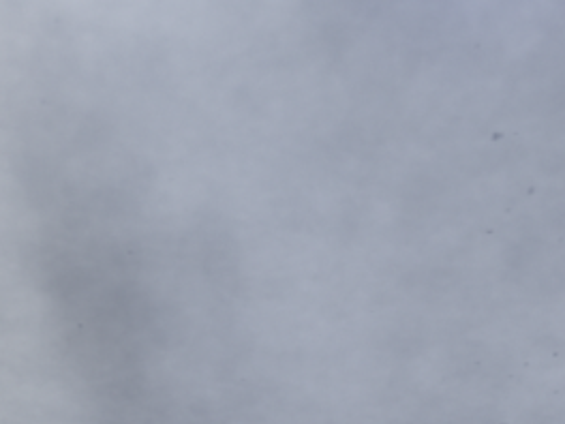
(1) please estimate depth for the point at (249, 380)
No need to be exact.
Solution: Somewhere near 95 cm.
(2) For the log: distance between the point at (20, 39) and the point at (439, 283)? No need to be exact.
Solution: Looks like 41 cm.
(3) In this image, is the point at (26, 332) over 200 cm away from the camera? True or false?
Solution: False
